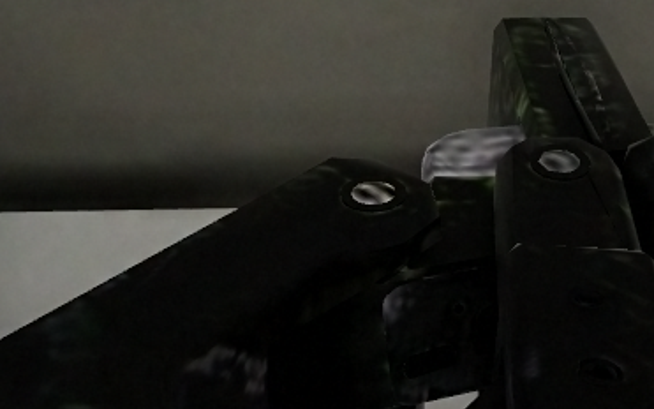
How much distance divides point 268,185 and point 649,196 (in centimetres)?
11.7

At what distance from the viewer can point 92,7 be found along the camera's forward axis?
0.624 ft

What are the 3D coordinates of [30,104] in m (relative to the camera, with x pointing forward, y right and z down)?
(0.212, -0.048, -0.016)

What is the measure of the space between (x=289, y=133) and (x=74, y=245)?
0.04m

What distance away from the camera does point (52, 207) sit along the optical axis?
9.48 inches

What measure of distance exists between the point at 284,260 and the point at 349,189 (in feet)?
0.04

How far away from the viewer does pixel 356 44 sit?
197 millimetres

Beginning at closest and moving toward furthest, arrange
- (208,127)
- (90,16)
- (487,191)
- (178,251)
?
(178,251), (487,191), (90,16), (208,127)

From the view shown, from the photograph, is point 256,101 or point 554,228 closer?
point 554,228

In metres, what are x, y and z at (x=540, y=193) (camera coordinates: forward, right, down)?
(0.124, 0.020, -0.001)

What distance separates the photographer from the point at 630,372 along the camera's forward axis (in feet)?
0.31

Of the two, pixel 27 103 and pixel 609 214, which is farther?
pixel 27 103

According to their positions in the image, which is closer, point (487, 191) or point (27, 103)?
point (487, 191)

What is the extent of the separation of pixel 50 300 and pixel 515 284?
0.13 metres

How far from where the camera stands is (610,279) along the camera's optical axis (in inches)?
4.06

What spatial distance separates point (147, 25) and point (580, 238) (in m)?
0.10

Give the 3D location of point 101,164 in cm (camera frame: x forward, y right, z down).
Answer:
(22.8, -3.9, -0.7)

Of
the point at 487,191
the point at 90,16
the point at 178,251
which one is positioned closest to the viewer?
the point at 178,251

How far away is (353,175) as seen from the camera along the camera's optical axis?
126 mm

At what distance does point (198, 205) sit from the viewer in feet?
0.79

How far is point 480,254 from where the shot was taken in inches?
4.91

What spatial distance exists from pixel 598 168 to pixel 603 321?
1.26 inches

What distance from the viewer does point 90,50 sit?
0.20 meters
